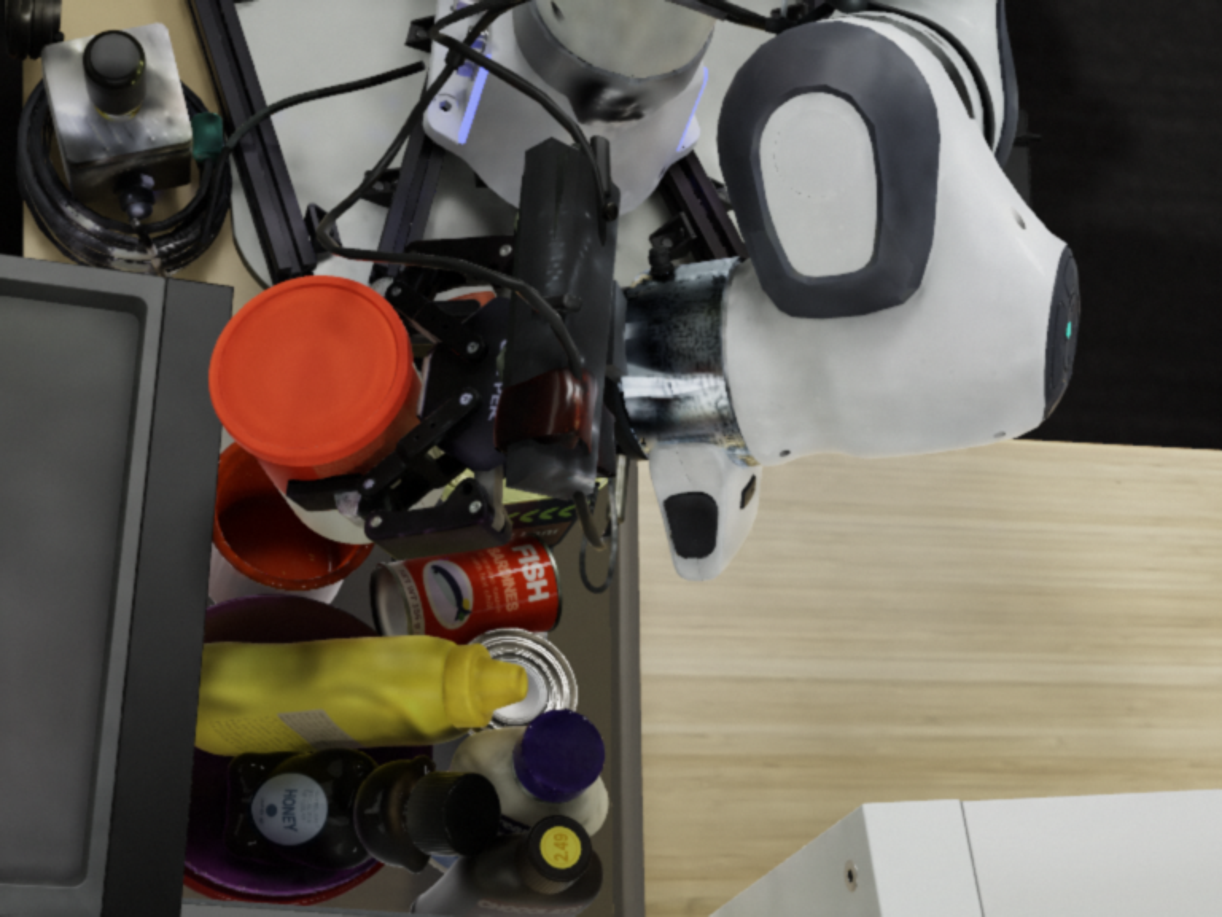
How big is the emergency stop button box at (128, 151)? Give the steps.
Real span ≈ 11.8 cm
Opposite edges: (100, 33), (144, 219)
Span in pixels = sqrt((144 - 100)^2 + (219 - 33)^2) = 191 px
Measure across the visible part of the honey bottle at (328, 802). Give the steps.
Real span ≈ 5.9 cm
Opposite edges: (325, 869), (332, 746)
Span in pixels = sqrt((332 - 325)^2 + (869 - 746)^2) = 123 px
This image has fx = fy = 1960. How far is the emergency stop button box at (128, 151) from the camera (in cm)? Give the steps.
Distance = focal length * real span / span in pixels = 1960 * 11.8 / 191 = 121.1 cm
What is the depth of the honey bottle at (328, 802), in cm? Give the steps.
Distance = focal length * real span / span in pixels = 1960 * 5.9 / 123 = 94.0 cm
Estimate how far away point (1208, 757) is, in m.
1.196
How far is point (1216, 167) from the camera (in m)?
2.598
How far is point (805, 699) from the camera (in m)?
1.141
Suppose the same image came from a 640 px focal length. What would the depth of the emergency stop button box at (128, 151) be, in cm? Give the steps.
Distance = focal length * real span / span in pixels = 640 * 11.8 / 191 = 39.5 cm
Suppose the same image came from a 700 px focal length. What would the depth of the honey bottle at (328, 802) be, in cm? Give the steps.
Distance = focal length * real span / span in pixels = 700 * 5.9 / 123 = 33.6 cm
